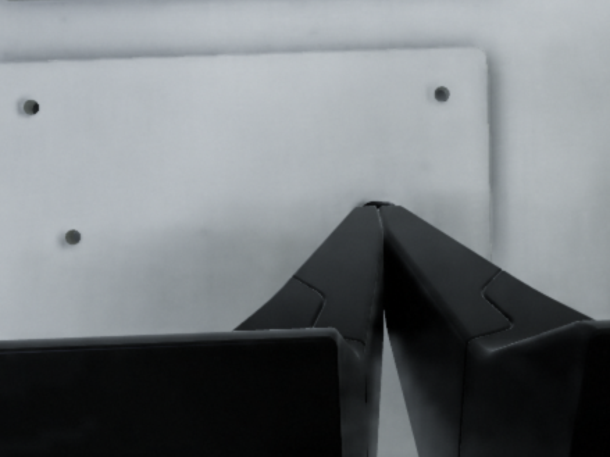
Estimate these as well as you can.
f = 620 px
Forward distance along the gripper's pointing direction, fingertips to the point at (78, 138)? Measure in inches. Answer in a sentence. The axial distance from the jaws to the point at (78, 138) is 1.2 in.
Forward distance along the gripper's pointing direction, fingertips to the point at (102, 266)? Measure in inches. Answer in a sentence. The axial distance from the jaws to the point at (102, 266) is 0.8 in.
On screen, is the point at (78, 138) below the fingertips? No.
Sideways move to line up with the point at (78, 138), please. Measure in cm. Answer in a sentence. Laterally, the point at (78, 138) lies away from the gripper tips by 6.3 cm to the left.
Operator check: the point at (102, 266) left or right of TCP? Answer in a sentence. To bring the tool in line with the point at (102, 266), nudge it left.
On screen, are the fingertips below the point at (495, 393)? No.
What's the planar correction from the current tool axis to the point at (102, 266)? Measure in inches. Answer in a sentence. To center the point at (102, 266) on the tool axis, the gripper moves 2.3 in to the left and 0.7 in down.
